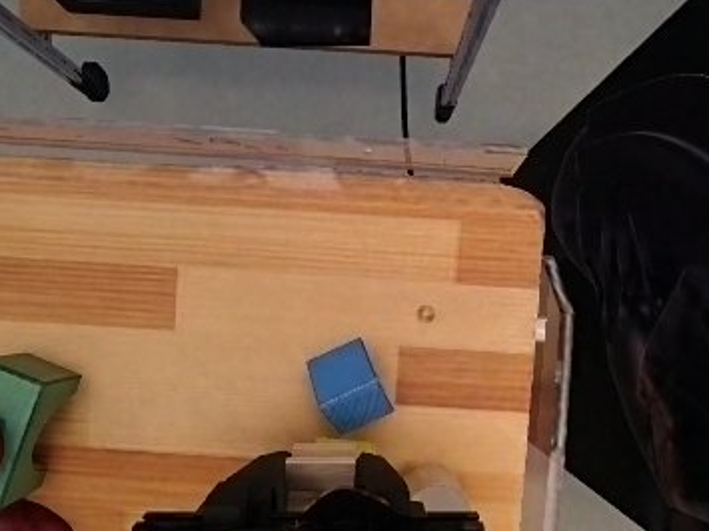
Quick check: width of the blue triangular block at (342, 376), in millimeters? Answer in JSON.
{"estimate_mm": 29}
